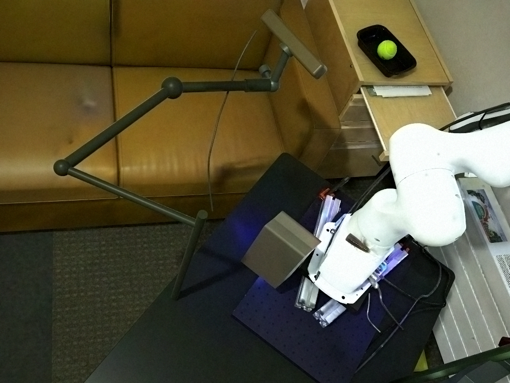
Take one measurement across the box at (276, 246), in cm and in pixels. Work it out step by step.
Real size ≈ 10.9 cm
Edge pixels: (259, 233), (299, 265)
Size in pixels = sqrt((299 - 259)^2 + (265 - 233)^2) = 51 px
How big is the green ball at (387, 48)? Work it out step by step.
Real size ≈ 6.5 cm
Edge pixels: (387, 40), (387, 59)
Size in pixels = 59 - 40 = 19 px
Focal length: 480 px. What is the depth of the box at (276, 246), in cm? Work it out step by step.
Distance from the camera = focal length * real size / size in pixels = 480 * 10.9 / 51 = 102.6 cm
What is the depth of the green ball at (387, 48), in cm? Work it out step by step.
Distance from the camera = focal length * real size / size in pixels = 480 * 6.5 / 19 = 164.2 cm
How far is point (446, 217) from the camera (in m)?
0.854
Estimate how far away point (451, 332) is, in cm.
178.3
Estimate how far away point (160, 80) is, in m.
1.834
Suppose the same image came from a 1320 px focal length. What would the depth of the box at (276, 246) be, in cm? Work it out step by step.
Distance from the camera = focal length * real size / size in pixels = 1320 * 10.9 / 51 = 282.1 cm
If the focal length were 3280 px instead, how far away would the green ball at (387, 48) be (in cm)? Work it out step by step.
Distance from the camera = focal length * real size / size in pixels = 3280 * 6.5 / 19 = 1122.1 cm
